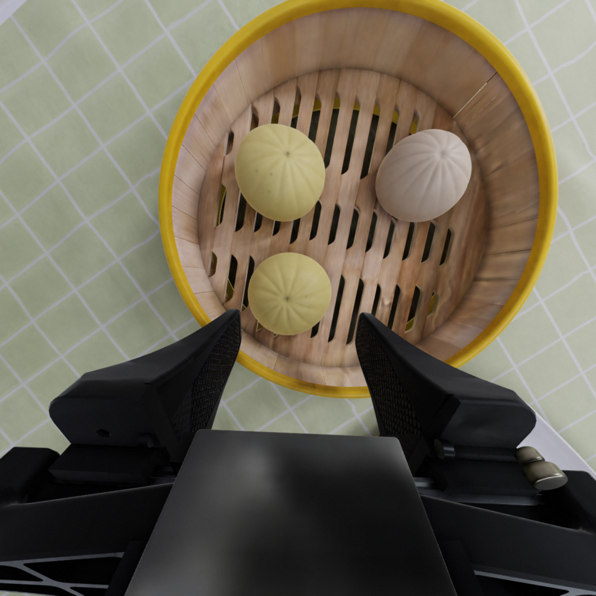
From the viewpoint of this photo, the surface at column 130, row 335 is 19 cm away.
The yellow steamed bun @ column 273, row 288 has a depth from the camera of 12 cm.
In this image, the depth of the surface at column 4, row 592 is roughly 21 cm.
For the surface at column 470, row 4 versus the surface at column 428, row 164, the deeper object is the surface at column 470, row 4.
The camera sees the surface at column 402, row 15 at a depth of 11 cm.
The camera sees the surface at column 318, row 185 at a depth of 12 cm.
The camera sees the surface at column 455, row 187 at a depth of 12 cm.
